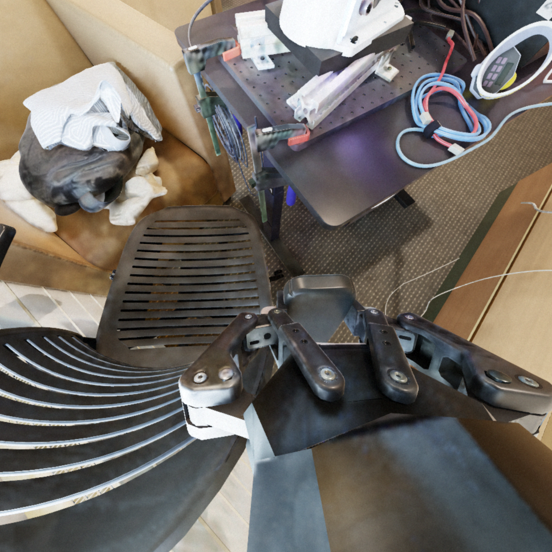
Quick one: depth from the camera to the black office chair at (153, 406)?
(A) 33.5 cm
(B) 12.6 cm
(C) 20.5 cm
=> C
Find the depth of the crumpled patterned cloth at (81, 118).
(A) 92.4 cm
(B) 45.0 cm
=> B
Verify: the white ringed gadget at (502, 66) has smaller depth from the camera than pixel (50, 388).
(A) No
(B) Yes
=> A
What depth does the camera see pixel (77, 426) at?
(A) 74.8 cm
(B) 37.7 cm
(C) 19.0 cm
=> C
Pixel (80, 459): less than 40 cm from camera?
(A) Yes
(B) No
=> A
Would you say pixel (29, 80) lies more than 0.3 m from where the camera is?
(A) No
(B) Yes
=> B
